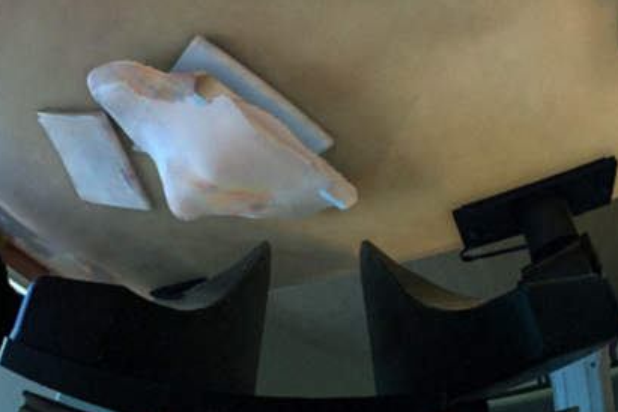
Should the jaws be shifted right to match up with the folded towel at (101, 148)?
A. Yes
B. No

B

Identify whether the crumpled white towel at (223, 133) is left or right of the gripper in the image.
A. left
B. right

A

Follow the gripper's pointing line: does it get within 2 inches of point (221, 23)?
A. Yes
B. No

B

lateral offset of point (98, 109) from the gripper fingers?
A. 9.0 inches left
B. 9.0 inches right

A

Along the line the hand is pointing, how far ahead of the fingertips does the folded towel at (101, 148) lie?
A. 11.9 inches
B. 6.4 inches

B

Robot self-check: advance 3 inches in gripper direction; still short of point (221, 23)?
A. Yes
B. No

A

How far past the fingertips, in the pointing direction, is the crumpled white towel at (223, 133)?
A. 2.2 inches
B. 1.3 inches
C. 3.8 inches

C

